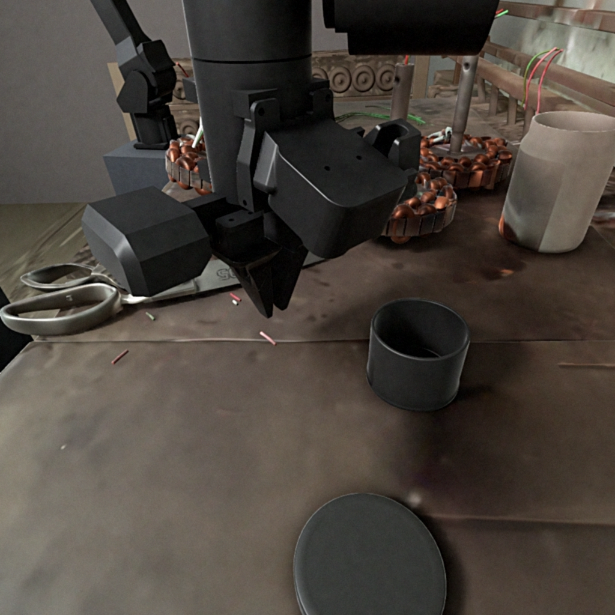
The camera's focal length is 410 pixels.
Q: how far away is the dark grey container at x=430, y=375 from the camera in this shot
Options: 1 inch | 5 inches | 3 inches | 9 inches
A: 9 inches
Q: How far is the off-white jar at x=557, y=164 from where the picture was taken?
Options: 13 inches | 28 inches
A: 13 inches
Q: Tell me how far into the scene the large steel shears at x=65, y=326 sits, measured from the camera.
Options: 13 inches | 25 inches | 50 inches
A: 13 inches
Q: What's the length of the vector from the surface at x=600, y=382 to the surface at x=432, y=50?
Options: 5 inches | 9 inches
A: 9 inches
